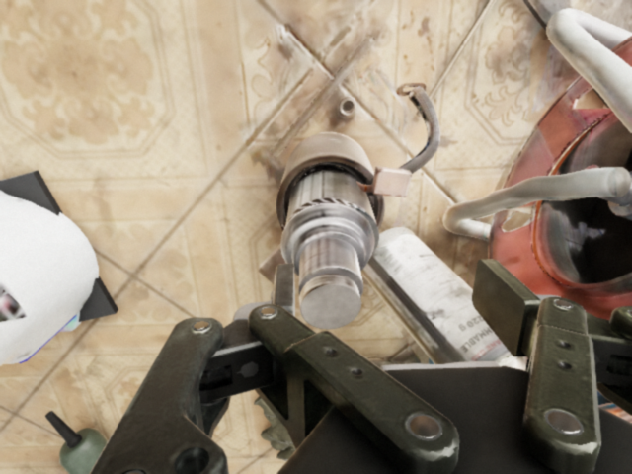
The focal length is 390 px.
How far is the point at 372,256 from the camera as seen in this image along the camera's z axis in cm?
37.4

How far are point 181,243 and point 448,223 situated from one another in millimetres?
273

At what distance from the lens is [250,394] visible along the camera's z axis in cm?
50.7

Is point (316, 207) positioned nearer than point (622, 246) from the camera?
Yes

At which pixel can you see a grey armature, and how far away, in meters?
[324, 251], 0.203 meters

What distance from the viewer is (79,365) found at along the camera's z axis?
1.595 feet

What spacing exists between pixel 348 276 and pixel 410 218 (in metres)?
0.229

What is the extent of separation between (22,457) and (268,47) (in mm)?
657

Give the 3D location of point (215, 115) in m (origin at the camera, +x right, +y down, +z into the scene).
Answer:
(-0.091, -0.111, 0.355)

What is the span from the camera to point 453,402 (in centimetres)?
8.3

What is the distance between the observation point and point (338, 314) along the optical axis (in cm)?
19.0

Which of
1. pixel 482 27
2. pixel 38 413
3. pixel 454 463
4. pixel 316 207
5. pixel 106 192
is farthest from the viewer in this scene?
pixel 38 413

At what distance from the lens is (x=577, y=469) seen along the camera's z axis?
0.214 ft

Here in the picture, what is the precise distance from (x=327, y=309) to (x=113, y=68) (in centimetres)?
29.8

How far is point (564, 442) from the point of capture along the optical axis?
6.5 cm

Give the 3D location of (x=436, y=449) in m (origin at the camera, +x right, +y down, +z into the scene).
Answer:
(0.020, 0.035, 0.064)

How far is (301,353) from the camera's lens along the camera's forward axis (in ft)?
0.295

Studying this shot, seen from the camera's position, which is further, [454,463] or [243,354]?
[243,354]
